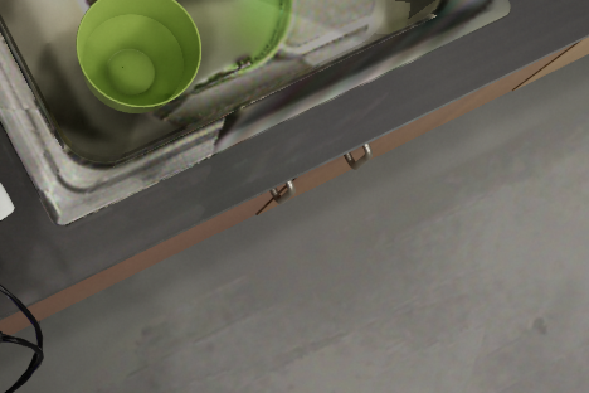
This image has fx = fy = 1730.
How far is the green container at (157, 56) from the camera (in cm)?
196.9
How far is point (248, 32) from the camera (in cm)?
208.8
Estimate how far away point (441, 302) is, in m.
2.846
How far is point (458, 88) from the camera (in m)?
1.983
